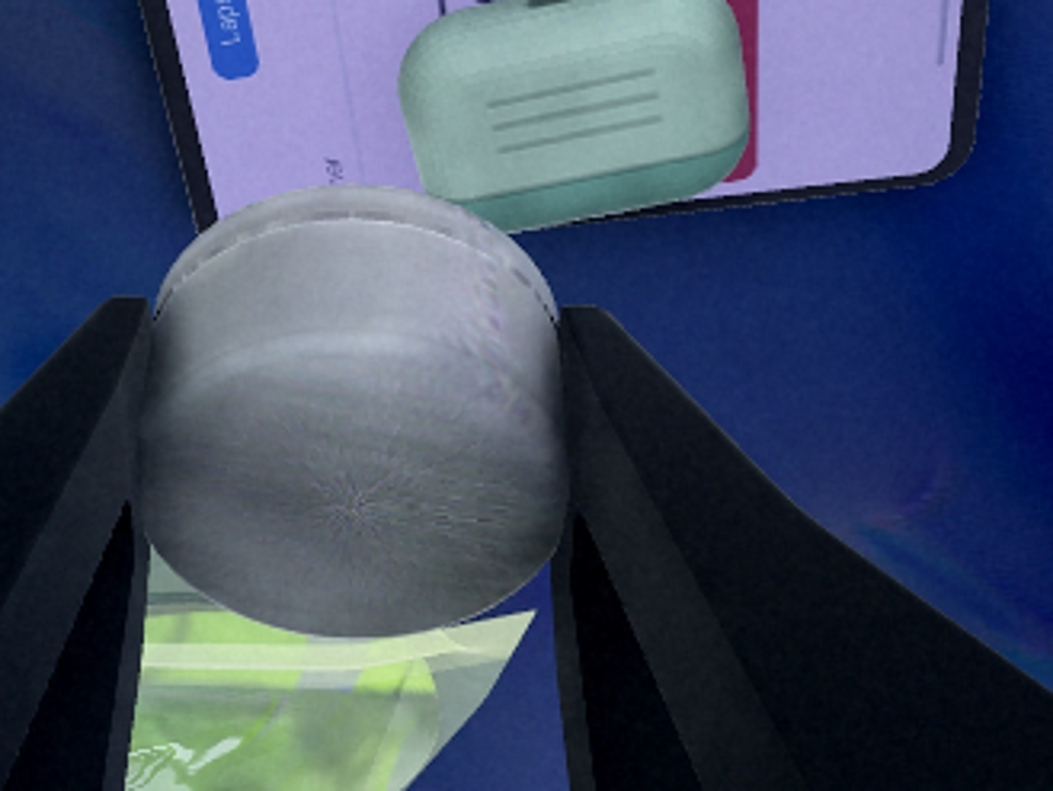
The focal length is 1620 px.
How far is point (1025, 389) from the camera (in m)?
0.358
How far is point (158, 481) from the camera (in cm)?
11.0
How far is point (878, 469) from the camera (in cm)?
37.4
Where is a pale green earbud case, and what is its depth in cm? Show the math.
Position in the image: (580, 65)
Edge pixels: (409, 135), (742, 68)
Size in pixels = sqrt((742 - 409)^2 + (135 - 68)^2) = 340 px
Real size: about 5.9 cm
Depth = focal length * real size / size in pixels = 1620 * 5.9 / 340 = 28.1 cm
